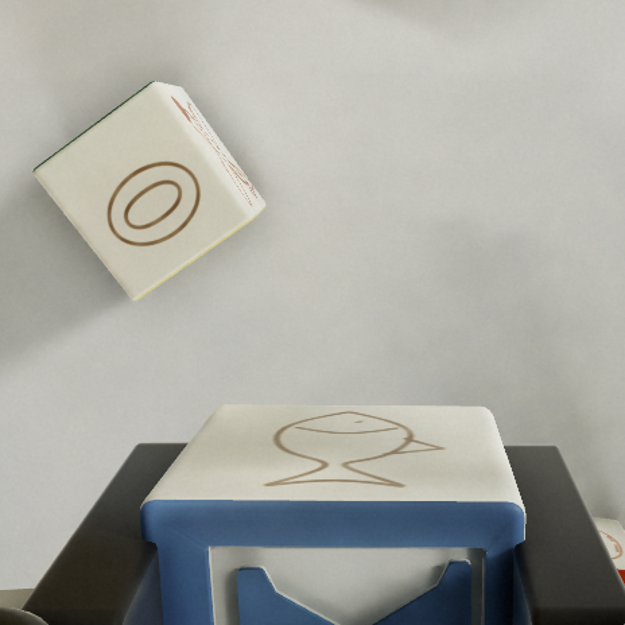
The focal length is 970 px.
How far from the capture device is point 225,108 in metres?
0.216

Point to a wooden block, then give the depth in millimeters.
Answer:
(333, 552), 75 millimeters

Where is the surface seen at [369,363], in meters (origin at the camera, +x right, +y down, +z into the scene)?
(0.013, 0.012, 0.225)

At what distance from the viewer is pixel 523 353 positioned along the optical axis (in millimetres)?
223

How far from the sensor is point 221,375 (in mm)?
227

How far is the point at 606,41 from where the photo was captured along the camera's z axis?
0.210m

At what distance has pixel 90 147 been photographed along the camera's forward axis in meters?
0.188

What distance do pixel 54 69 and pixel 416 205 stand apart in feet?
0.269

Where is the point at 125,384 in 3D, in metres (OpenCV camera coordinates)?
(-0.043, 0.017, 0.229)

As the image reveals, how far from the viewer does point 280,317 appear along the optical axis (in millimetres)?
224

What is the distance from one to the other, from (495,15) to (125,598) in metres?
0.173

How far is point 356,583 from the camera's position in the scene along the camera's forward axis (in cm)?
7.5

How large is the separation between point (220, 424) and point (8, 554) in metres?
0.165

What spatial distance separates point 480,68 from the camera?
21.2 cm
